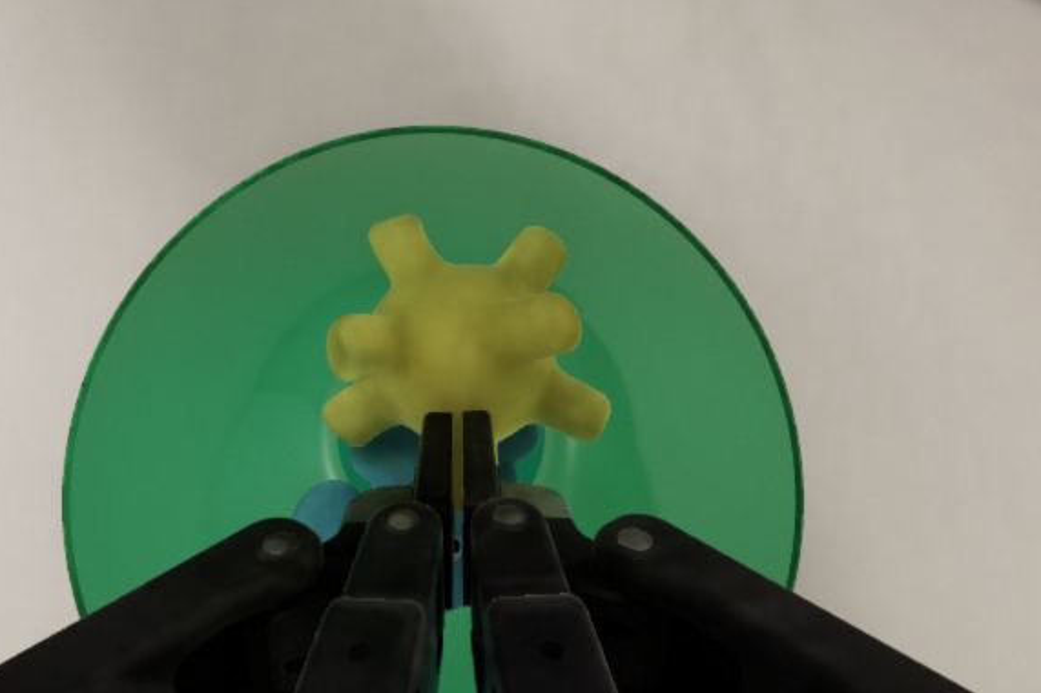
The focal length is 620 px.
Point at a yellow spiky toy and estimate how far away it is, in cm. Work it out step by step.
Location: (496, 309)
Edge pixels: (328, 354), (566, 375)
Size in pixels = sqrt((566 - 328)^2 + (375 - 354)^2) = 239 px
True size ≈ 5.9 cm
Distance from the camera = focal length * true size / size in pixels = 620 * 5.9 / 239 = 15.3 cm
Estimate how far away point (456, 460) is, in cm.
13.1
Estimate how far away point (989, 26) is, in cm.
22.2
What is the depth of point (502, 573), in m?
0.084
